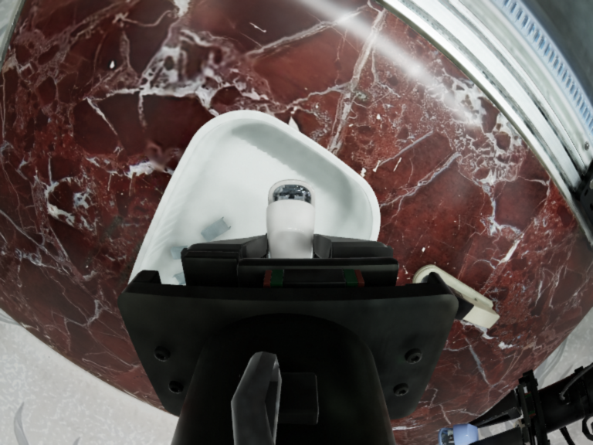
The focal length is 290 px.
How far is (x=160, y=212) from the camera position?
216 millimetres

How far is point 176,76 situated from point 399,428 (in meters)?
0.70

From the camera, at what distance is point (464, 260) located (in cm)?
31.8

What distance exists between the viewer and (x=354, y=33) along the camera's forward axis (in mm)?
222

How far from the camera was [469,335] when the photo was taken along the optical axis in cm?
37.5

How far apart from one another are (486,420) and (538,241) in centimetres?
24.7

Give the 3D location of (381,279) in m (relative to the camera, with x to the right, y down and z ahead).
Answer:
(0.027, 0.018, 0.090)

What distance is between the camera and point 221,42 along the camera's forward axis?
223mm

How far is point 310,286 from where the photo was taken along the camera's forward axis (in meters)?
0.08

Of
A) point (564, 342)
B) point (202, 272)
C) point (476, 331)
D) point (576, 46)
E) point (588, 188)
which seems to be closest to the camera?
point (202, 272)

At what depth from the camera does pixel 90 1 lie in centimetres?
19.0

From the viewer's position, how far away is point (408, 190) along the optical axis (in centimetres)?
28.2

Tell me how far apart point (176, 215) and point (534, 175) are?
41.4 centimetres

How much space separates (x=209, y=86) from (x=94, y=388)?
1.930 feet

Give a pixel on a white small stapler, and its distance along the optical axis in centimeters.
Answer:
[284, 233], 14.3 centimeters

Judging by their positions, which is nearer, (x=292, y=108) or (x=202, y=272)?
(x=202, y=272)

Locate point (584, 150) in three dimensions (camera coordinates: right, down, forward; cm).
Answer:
(39.4, -9.9, 25.5)

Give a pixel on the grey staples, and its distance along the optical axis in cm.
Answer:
(215, 229), 28.5 cm

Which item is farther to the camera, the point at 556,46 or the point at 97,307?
the point at 97,307
